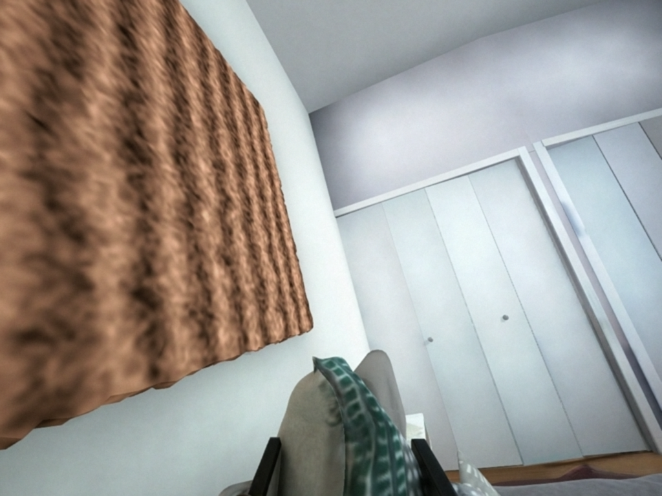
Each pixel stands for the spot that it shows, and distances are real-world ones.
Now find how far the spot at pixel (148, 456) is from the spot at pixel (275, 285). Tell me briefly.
Estimated: 20.7 inches.

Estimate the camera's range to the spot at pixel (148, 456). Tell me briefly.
Depth: 15.2 inches.

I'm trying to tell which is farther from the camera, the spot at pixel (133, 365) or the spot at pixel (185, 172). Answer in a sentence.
The spot at pixel (185, 172) is the more distant one.

